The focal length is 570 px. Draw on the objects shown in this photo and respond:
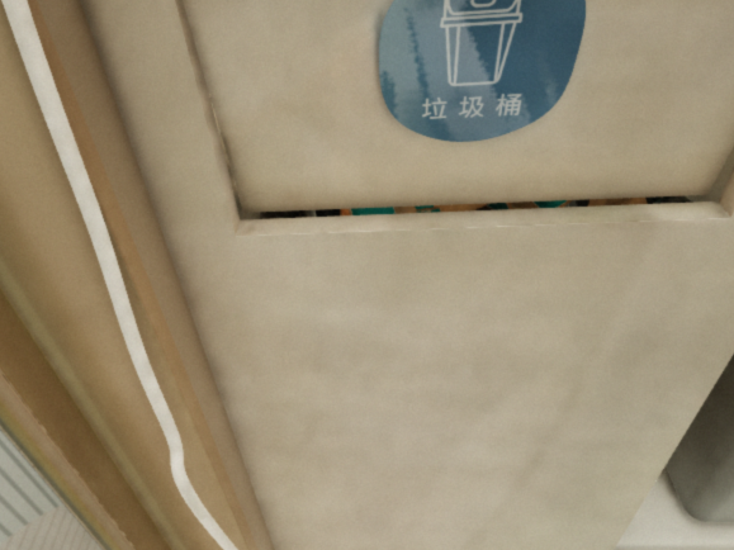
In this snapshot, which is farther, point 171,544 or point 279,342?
point 171,544

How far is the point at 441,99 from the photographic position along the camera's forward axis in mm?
309

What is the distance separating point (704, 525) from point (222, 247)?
0.709 meters

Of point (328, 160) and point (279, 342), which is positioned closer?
point (328, 160)

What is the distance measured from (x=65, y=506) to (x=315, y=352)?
0.671 ft

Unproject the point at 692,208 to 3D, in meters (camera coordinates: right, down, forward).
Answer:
(0.199, -0.041, 0.354)

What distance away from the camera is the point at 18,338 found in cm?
32.2

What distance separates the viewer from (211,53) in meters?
0.287

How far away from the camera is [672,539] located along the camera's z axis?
0.709 meters

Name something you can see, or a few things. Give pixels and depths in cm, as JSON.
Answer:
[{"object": "white cable", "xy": [36, 61], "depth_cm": 21.5}]

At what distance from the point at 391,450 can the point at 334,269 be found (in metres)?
0.228

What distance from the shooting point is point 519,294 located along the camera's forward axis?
38.8 centimetres

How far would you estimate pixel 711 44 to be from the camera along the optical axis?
0.289 metres

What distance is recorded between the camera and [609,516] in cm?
60.9

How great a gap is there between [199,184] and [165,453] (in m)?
0.221

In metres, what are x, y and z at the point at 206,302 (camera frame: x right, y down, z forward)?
(-0.113, 0.019, 0.393)

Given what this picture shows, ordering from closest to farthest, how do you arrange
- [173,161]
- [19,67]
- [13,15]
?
[13,15]
[19,67]
[173,161]

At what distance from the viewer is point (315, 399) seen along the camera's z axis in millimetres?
470
